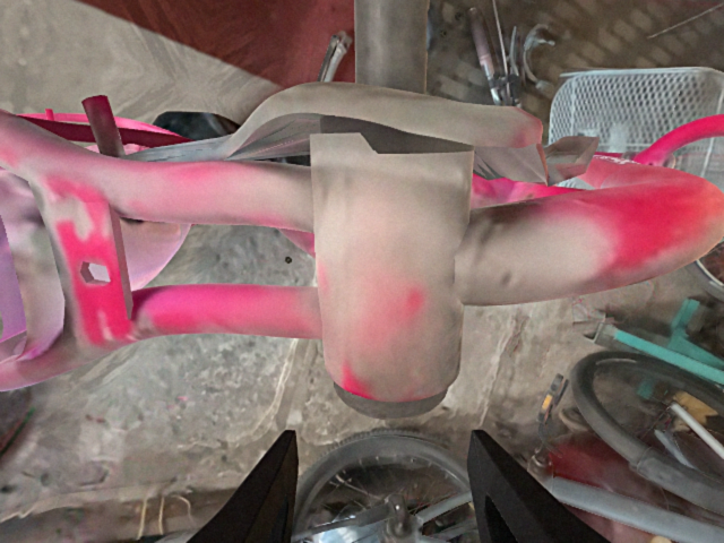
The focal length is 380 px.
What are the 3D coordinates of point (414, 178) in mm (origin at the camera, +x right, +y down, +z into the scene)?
(11, -19, 77)

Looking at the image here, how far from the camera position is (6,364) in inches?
4.44

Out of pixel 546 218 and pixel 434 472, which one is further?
pixel 434 472

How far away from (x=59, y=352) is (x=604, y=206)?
15.9cm

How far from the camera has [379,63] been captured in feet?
0.263

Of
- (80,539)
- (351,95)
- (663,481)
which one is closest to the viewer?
(351,95)

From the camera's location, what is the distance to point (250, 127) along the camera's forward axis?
0.080 m

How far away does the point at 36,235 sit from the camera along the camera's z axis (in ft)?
0.327

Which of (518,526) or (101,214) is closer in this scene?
(518,526)

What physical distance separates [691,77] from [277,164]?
608mm

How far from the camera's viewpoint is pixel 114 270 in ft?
0.318

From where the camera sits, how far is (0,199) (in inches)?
3.77

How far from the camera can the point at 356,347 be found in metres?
0.089

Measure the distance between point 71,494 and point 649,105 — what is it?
1.096 m

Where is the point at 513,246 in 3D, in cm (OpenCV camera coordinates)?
(3.5, -0.6, 8.8)

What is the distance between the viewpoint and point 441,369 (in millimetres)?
92

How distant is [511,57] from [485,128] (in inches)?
32.59
